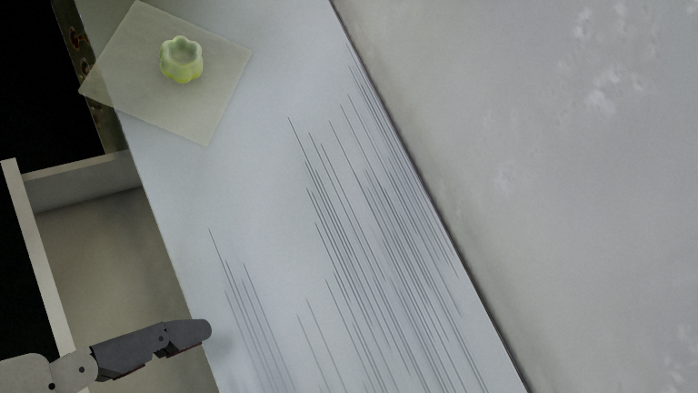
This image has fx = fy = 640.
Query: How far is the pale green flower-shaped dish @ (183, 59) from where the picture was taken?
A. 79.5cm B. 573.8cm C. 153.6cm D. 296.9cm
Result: A
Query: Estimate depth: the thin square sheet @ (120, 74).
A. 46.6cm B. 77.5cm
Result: B
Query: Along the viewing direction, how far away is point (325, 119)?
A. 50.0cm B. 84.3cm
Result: B
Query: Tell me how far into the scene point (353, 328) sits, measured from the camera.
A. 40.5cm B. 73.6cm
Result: B
